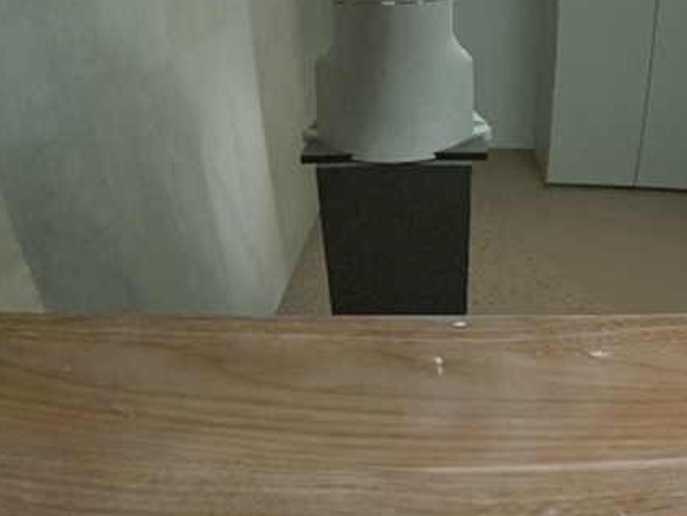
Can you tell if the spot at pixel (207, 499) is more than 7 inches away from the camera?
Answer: yes
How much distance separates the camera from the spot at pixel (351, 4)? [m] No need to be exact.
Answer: Roughly 0.48 meters.
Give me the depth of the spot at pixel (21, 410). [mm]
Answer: 287 millimeters or so.
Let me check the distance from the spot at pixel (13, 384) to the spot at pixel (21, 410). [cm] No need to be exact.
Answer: The distance is about 3 centimeters.
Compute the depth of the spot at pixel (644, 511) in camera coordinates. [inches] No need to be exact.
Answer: It's 8 inches away.
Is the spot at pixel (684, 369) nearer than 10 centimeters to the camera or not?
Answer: no
